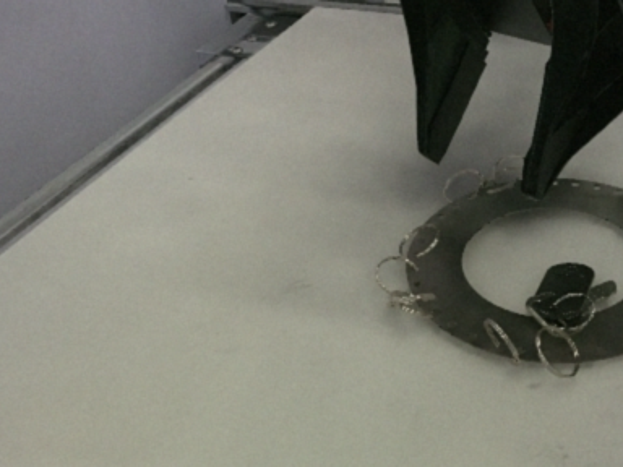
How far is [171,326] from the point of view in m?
0.447

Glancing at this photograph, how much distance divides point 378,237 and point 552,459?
0.168m

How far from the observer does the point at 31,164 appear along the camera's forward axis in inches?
25.45

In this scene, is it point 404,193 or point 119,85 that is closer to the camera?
point 404,193

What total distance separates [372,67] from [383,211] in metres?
0.181

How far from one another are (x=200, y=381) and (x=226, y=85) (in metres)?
0.301

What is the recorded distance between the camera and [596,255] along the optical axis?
44.0 centimetres

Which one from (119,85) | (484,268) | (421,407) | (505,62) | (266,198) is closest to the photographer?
(421,407)

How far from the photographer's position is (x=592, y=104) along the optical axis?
443 mm

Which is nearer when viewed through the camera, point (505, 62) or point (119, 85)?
point (505, 62)

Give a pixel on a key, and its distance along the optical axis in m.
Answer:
(554, 291), 0.410 m

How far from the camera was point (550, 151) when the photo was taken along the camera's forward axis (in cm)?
43.2

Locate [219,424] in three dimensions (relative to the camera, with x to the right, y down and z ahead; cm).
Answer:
(-3.9, 8.2, 38.9)

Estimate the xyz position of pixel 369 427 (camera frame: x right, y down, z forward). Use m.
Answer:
(0.024, 0.080, 0.375)

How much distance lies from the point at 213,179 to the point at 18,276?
0.417ft

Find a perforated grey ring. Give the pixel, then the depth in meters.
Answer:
[446, 255], 0.450 meters

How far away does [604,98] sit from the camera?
17.38 inches

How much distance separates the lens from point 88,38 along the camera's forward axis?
67.0cm

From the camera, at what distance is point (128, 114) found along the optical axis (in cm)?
72.2
